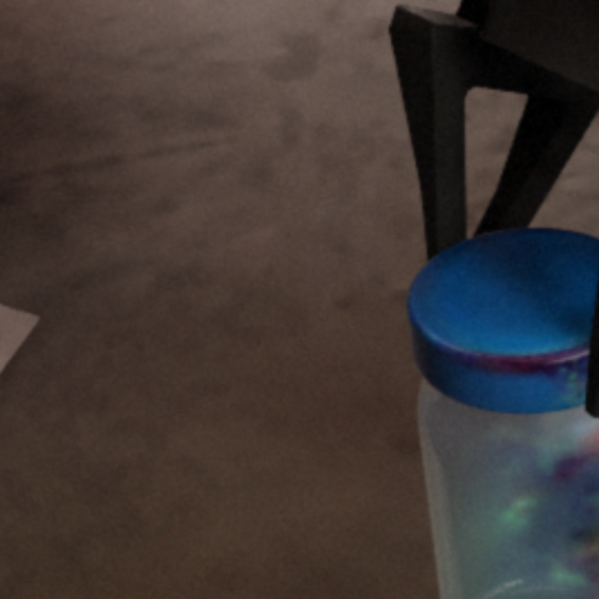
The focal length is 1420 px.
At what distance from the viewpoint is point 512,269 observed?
357 mm

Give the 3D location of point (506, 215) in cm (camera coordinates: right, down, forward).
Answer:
(5.5, -2.2, 37.8)

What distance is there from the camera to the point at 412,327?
0.346 metres

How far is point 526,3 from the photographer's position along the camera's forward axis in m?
0.317

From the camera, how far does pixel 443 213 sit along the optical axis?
365mm

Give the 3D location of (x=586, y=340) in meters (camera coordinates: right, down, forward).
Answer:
(0.066, 0.010, 0.329)

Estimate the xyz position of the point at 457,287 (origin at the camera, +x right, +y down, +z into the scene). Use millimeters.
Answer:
(39, -3, 354)

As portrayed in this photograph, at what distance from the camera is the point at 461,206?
367 mm

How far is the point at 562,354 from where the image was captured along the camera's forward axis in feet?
1.070

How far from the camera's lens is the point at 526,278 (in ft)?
1.158

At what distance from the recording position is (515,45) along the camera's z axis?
319 mm

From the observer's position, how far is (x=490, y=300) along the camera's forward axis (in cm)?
34.7
